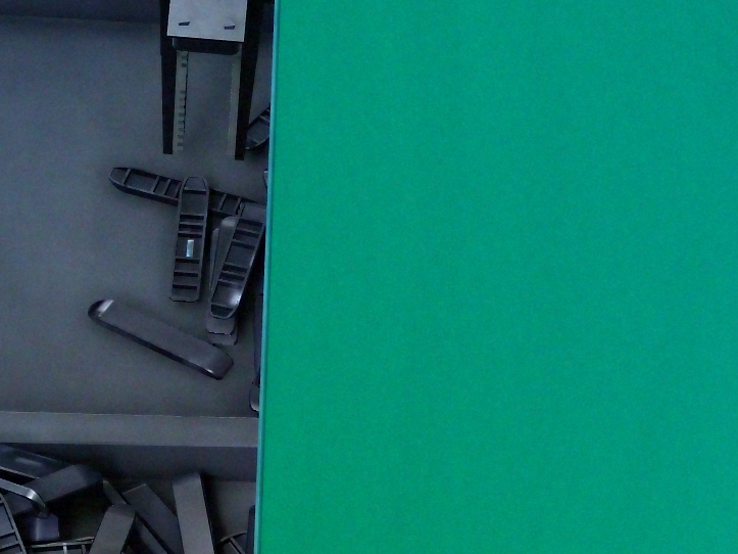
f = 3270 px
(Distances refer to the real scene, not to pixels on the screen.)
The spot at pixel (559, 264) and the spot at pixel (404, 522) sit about 7.1 centimetres from each other.
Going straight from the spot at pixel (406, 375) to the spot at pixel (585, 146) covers 7.1 centimetres.
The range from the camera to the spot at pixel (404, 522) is 58.1 centimetres.
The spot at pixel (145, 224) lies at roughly 126.0 centimetres from the camera.
